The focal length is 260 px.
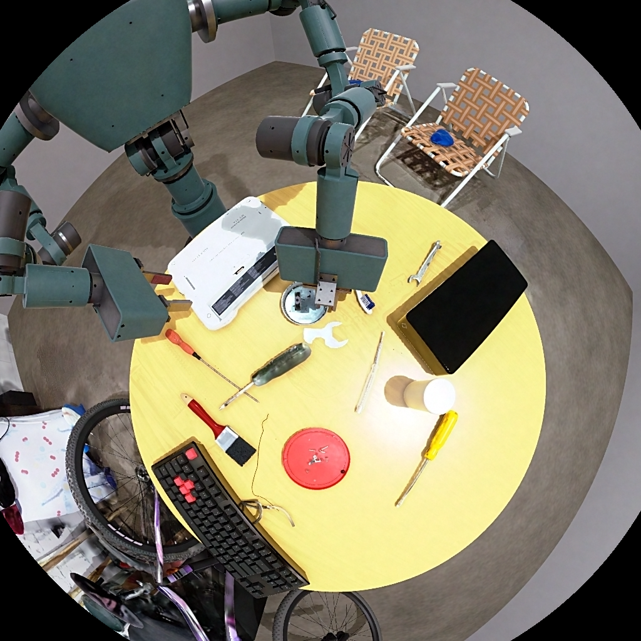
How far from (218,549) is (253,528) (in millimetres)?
106

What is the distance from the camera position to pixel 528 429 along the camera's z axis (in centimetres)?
41.0

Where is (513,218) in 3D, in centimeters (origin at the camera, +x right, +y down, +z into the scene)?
(144.6, -76.2, 143.7)

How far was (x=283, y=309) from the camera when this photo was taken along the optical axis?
0.470m

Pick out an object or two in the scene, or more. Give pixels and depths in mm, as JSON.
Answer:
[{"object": "garden chair", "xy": [391, 87], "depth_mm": 1252}, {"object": "black case", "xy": [442, 344], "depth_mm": 402}, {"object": "yellow handled screwdriver", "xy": [447, 420], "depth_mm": 404}, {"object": "black keyboard", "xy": [240, 539], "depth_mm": 331}, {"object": "red round lid", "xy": [314, 481], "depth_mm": 401}, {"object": "bicycle", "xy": [122, 407], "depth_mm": 824}]

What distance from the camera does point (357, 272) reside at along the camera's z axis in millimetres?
353

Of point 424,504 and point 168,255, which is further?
point 168,255

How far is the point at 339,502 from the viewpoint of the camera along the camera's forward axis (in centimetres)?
39.2

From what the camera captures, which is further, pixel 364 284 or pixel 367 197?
pixel 367 197

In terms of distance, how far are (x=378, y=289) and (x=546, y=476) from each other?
5.834 feet

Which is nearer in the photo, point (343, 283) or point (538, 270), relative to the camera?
point (343, 283)

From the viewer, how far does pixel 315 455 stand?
0.411m

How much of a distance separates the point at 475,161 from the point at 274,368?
5.448 ft

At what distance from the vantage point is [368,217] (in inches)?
21.23

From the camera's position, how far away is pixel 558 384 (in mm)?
1128

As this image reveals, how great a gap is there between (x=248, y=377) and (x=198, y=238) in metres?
0.321

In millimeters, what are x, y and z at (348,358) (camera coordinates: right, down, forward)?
(51, 69, 461)

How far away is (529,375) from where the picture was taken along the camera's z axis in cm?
44.2
